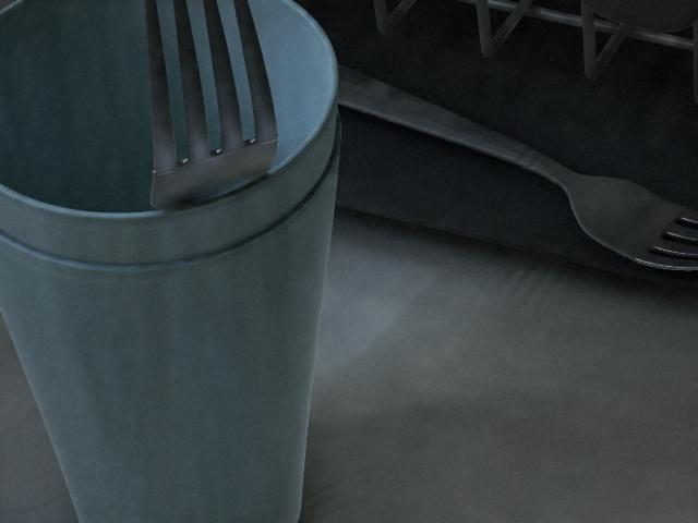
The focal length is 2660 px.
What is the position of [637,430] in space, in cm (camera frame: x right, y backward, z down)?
(7.6, -70.2, 4.5)

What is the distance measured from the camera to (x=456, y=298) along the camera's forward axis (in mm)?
742

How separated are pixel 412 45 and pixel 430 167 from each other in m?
0.055

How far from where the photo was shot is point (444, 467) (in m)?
0.695

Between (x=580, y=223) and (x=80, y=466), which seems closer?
(x=80, y=466)

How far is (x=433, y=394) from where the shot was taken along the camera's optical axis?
0.715m

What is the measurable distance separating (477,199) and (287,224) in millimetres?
171

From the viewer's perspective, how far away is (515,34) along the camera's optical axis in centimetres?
79.3

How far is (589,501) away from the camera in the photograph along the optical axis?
68.5 centimetres

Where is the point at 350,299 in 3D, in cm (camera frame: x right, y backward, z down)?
(0.0, -74.3, 1.1)

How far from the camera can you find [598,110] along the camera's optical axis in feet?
2.515

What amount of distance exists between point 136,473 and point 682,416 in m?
0.160

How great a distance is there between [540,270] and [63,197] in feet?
0.530

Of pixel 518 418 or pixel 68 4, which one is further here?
pixel 518 418

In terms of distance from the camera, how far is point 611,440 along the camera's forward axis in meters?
0.700

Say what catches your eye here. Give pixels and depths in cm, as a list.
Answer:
- silver fork (207,175): 55.0 cm
- light blue cup (191,353): 59.1 cm

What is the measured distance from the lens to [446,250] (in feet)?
2.482

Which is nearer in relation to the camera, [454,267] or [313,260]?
[313,260]
